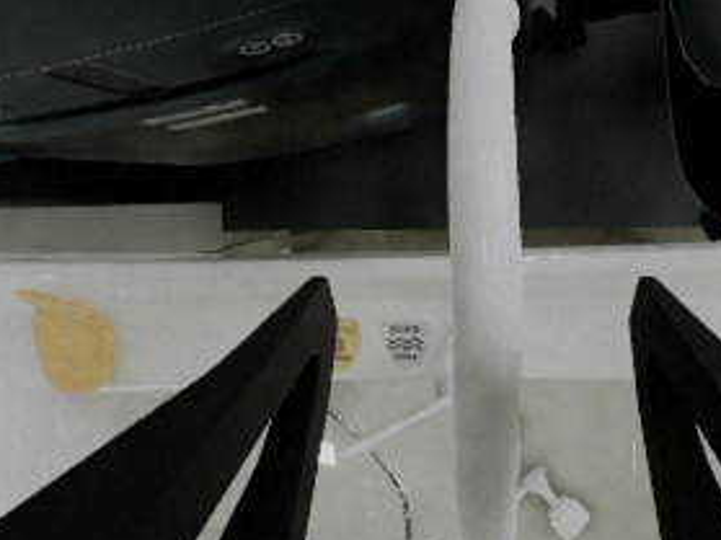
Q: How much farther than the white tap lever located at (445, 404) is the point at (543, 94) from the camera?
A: Estimated 525 millimeters.
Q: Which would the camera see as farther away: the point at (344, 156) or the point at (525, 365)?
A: The point at (344, 156) is further away.
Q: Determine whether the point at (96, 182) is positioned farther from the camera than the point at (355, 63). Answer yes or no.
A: Yes
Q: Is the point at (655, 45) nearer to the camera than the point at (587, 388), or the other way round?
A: Looks like the point at (587, 388).
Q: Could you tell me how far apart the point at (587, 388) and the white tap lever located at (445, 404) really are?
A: Looks like 314 millimeters.
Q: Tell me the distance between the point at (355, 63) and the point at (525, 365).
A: Straight line: 286 millimeters.
